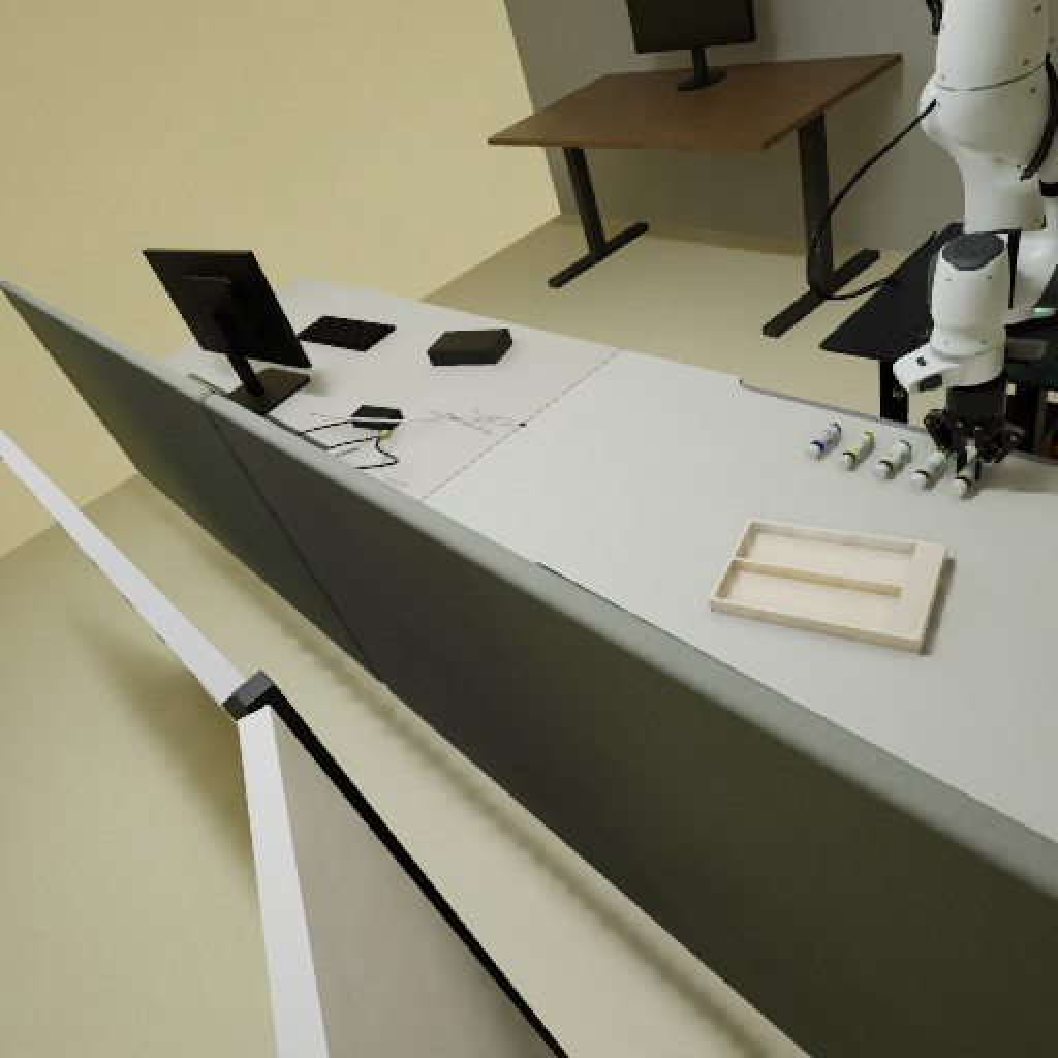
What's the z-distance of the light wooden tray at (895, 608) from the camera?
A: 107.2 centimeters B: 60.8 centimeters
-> A: 107.2 centimeters
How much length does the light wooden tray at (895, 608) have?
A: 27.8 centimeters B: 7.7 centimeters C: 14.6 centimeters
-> A: 27.8 centimeters
